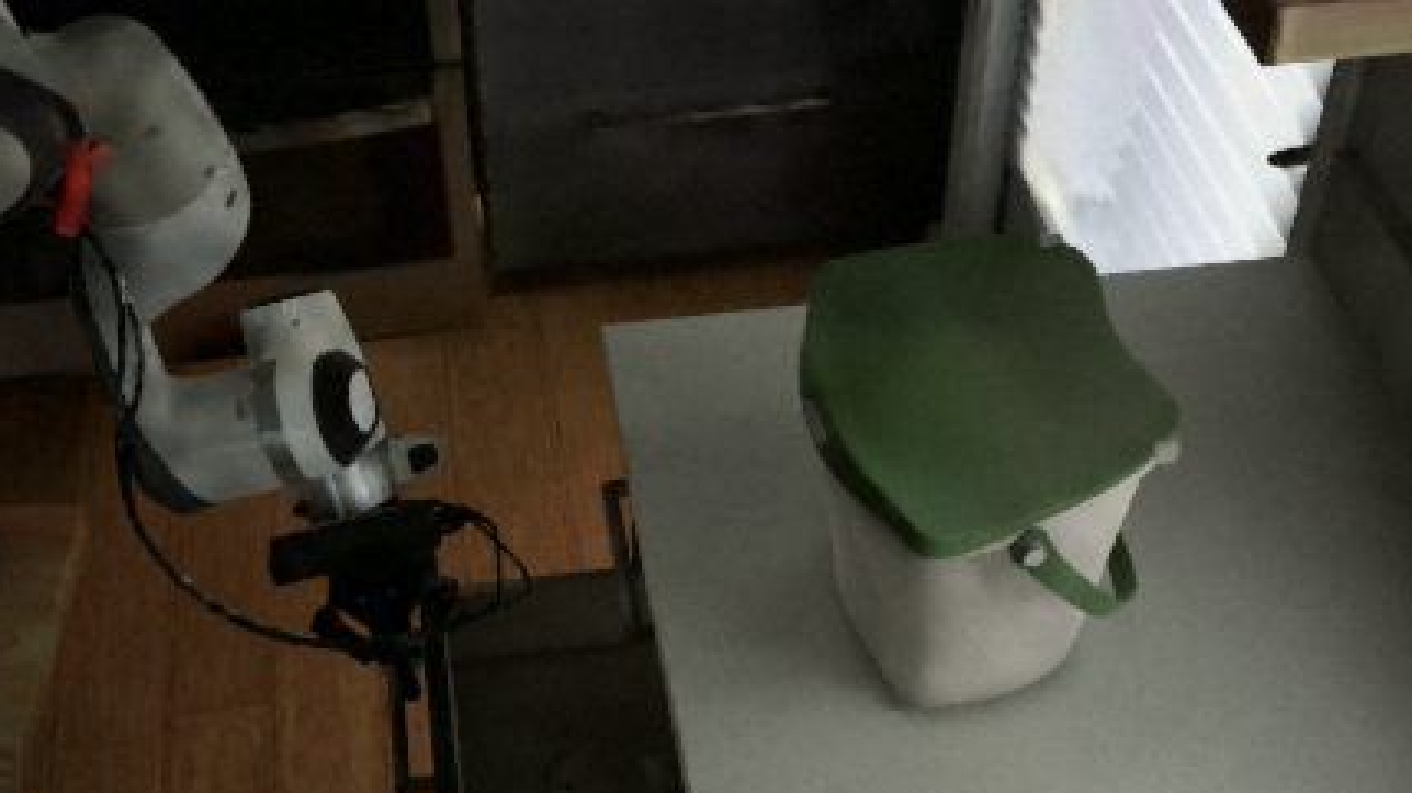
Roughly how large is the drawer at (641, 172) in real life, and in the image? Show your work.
Real size ≈ 64.7 cm
Edge pixels: (487, 190), (921, 141)
Size in pixels = sqrt((921 - 487)^2 + (190 - 141)^2) = 437 px
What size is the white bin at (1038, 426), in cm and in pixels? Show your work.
Real size ≈ 31.2 cm
Edge pixels: (955, 237), (1045, 677)
Size in pixels = sqrt((1045 - 955)^2 + (677 - 237)^2) = 449 px
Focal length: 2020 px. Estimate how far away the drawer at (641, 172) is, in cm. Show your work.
Depth = focal length * real size / size in pixels = 2020 * 64.7 / 437 = 299.1 cm
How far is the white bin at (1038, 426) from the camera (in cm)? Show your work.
Depth = focal length * real size / size in pixels = 2020 * 31.2 / 449 = 140.4 cm
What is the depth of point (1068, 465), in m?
1.256
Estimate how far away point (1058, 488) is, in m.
1.244
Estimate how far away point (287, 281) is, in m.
2.897
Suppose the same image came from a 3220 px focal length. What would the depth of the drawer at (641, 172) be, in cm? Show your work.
Depth = focal length * real size / size in pixels = 3220 * 64.7 / 437 = 476.7 cm
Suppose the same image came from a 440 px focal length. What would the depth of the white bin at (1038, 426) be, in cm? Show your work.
Depth = focal length * real size / size in pixels = 440 * 31.2 / 449 = 30.6 cm
